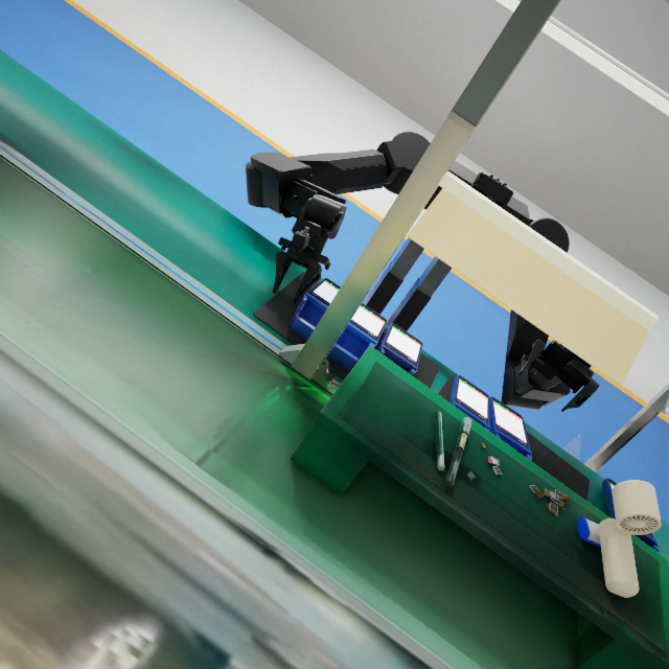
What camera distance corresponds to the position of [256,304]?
1313 mm

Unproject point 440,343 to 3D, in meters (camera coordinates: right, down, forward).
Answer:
(0.479, 0.040, 3.176)

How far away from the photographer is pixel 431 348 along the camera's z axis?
309.2 centimetres

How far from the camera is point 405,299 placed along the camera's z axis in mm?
2078

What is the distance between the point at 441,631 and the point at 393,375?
0.397 metres

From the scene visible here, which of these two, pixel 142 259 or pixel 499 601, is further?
pixel 142 259

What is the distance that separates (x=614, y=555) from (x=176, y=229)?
3.129 ft

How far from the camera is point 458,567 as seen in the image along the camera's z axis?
105.3cm

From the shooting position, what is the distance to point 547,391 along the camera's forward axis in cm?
162.1

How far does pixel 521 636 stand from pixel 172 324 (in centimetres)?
70.9

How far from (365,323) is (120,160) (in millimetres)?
619

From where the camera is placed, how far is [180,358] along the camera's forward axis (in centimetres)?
109.5

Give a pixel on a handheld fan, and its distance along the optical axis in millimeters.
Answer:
[617, 540], 1034 millimeters

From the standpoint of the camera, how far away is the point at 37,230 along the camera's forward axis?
1156 mm

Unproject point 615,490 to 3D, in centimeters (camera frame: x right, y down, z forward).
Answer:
(42.2, 23.5, 105.8)

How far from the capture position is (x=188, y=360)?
3.612 ft

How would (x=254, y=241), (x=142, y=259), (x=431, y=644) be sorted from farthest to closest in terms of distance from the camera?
1. (x=254, y=241)
2. (x=142, y=259)
3. (x=431, y=644)

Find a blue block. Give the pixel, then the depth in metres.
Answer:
[593,536], 1.063 metres

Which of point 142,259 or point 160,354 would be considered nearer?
point 160,354
